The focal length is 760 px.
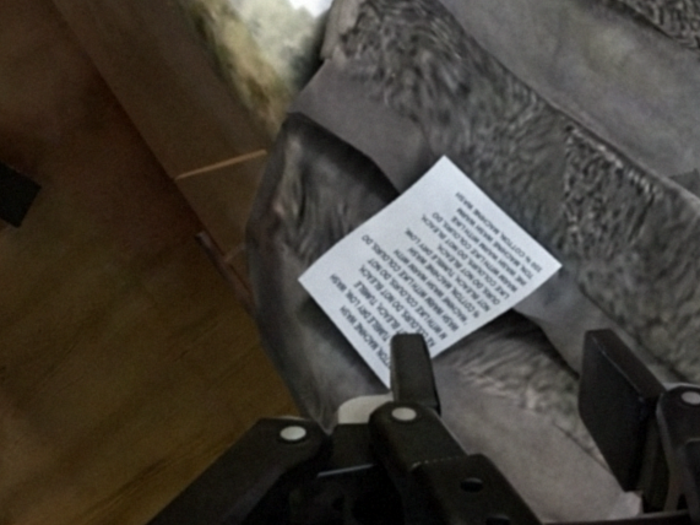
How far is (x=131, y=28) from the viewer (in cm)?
51.6

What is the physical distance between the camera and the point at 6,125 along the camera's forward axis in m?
0.939

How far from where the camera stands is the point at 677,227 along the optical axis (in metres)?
0.205

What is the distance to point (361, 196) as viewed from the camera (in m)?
0.224

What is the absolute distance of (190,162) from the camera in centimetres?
68.6

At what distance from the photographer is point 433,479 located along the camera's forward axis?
97mm

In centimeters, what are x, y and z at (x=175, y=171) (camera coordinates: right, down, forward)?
(-19.6, -10.2, 83.6)

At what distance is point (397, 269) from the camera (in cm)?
21.9

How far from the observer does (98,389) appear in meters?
1.007

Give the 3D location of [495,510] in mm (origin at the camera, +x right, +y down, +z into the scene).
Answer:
(18, 31, 90)

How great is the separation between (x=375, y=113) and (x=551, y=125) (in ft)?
0.181

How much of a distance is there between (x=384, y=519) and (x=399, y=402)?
0.020 meters

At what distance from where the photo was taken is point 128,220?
1.003 meters

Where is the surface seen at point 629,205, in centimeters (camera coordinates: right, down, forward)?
(8.2, -1.6, 21.2)

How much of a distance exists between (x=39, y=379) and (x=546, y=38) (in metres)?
0.928
